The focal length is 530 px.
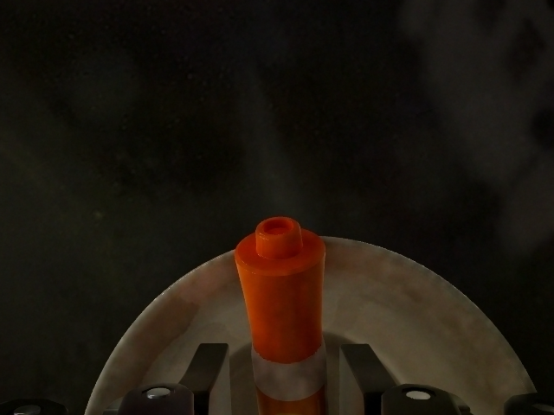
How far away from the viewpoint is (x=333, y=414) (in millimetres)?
182

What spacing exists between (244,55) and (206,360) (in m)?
0.17

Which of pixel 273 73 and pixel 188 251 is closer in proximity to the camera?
pixel 188 251

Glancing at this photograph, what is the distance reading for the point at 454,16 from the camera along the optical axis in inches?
10.10

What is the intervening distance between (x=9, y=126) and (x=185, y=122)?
7.9 cm

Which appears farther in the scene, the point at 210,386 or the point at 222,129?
the point at 222,129

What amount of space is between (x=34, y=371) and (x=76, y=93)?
0.12 metres

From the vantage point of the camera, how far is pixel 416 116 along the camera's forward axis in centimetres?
23.6

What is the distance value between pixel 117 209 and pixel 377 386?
15.3 centimetres

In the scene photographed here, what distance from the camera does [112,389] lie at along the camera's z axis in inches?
4.27

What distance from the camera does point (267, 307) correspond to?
10.4 centimetres

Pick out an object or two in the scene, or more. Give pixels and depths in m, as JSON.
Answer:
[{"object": "orange marker", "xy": [277, 388], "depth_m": 0.114}]

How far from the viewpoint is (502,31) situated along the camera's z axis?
0.829ft

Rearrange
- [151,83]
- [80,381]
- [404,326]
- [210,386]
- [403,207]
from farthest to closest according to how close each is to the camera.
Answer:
1. [151,83]
2. [403,207]
3. [80,381]
4. [404,326]
5. [210,386]

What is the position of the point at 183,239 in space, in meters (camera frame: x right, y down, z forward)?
(-0.038, 0.013, 0.215)

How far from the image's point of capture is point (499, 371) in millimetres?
109

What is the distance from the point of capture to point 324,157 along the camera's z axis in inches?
9.00

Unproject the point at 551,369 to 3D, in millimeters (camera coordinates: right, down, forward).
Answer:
(100, 59, 193)
